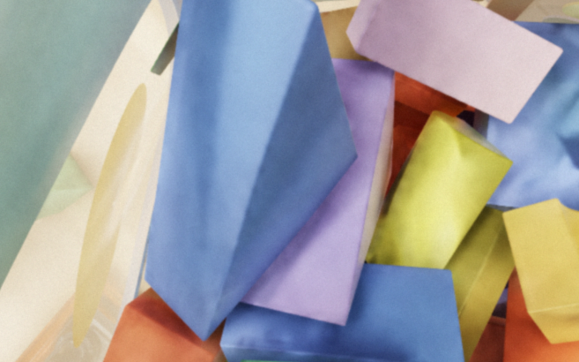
I'm checking: pixel (x=46, y=114) further than 4 centimeters from the camera? Write 1 for yes and 0 for no.
1
Camera distance of the blue toy block located at (x=285, y=139)?
9.3 centimeters
If you measured from the camera, would pixel (x=364, y=239) or pixel (x=304, y=178) be closer?
pixel (x=304, y=178)
Need the closer of pixel (x=360, y=328) and pixel (x=510, y=352) to the camera.
pixel (x=360, y=328)
